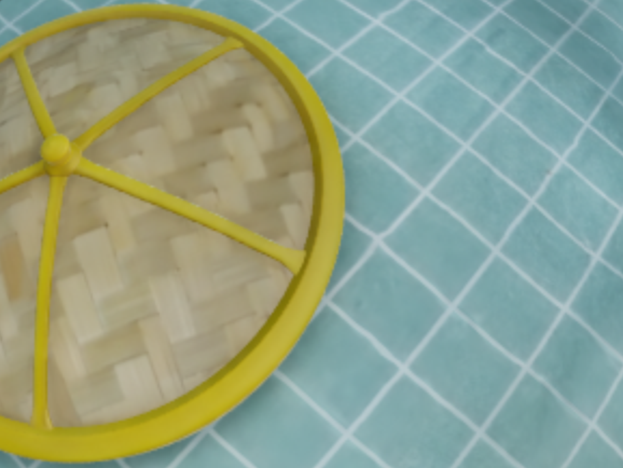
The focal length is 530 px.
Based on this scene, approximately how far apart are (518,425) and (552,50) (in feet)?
0.805

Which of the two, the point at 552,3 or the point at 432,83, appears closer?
the point at 432,83

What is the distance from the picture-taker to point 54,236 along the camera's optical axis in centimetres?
21.1

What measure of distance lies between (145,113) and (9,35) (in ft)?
0.515

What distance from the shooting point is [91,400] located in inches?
7.93

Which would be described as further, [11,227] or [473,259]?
[473,259]

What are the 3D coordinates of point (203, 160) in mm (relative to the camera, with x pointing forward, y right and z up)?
(237, -49, 33)

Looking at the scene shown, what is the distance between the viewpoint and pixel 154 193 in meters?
0.224

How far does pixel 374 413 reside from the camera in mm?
225

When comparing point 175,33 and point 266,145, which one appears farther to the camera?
point 175,33

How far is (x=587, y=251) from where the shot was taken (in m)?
0.263

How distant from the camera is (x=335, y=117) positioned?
285 millimetres

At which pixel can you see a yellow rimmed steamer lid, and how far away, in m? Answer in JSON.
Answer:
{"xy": [169, 197], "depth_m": 0.225}

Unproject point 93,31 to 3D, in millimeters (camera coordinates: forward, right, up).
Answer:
(282, -127, 121)

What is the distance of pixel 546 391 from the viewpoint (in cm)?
22.9

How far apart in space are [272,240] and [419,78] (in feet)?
0.456

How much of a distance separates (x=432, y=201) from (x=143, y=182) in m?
0.141

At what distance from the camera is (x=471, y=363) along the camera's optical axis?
237mm
